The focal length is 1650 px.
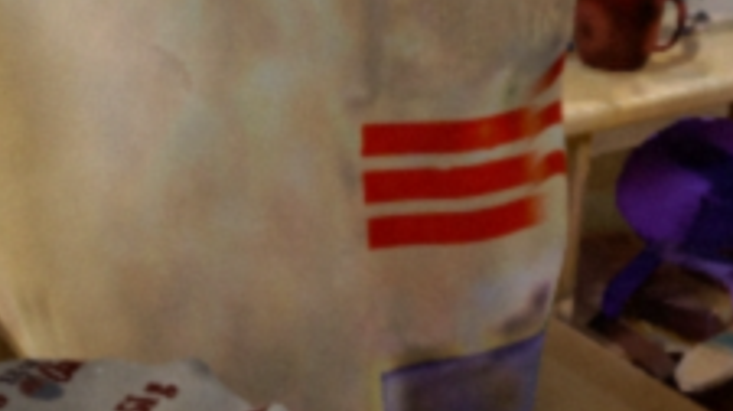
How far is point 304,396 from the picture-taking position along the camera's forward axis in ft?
1.554

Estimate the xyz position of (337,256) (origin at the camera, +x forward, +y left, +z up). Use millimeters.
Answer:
(474, 8, -15)

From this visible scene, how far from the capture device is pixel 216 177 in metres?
0.451

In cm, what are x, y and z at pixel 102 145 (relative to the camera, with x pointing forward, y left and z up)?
(44.2, 7.1, 1.6)

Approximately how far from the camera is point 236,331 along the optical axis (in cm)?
46.2

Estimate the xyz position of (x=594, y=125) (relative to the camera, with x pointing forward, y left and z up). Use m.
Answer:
(1.807, -0.247, 0.087)

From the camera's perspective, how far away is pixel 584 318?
2041mm

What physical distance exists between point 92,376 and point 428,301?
0.456ft

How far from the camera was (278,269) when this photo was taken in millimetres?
465

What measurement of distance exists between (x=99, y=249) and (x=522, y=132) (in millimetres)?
128

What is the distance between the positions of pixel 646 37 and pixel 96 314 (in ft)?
4.957

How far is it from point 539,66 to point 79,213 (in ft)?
0.457

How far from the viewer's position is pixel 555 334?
59.0 cm

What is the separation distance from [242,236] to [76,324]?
55 millimetres

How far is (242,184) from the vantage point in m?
0.456

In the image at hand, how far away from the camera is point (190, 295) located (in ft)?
1.492

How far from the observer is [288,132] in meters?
0.460
